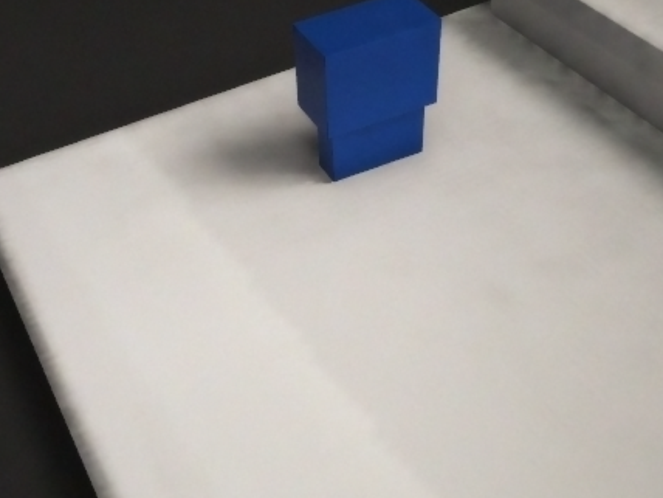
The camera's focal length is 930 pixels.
will need to grip the small blue block, how wide is it
Say it as you would aloud.
two centimetres
What distance is the small blue block from the camera at? Say it as you would aloud.
fifteen centimetres
